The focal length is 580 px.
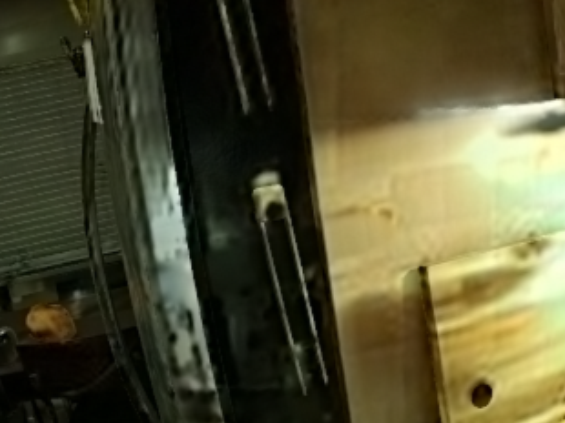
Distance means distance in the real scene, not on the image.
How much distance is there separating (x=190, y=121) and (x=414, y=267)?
10.48 inches

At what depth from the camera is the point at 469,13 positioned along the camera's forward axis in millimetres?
564

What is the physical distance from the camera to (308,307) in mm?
554

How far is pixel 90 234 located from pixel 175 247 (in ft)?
1.343

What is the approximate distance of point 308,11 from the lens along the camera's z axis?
515 mm

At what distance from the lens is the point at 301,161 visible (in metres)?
0.548

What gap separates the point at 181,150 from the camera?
0.520 m

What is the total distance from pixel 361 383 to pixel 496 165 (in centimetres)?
27.6

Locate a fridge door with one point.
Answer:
(155, 257)

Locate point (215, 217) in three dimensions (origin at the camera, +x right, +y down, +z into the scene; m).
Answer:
(-0.061, 0.006, 0.530)

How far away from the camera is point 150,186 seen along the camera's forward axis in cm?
51.4

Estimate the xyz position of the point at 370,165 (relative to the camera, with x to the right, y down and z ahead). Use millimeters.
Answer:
(85, -45, 550)

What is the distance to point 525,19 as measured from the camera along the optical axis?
1.922ft

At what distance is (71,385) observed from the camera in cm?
174.2
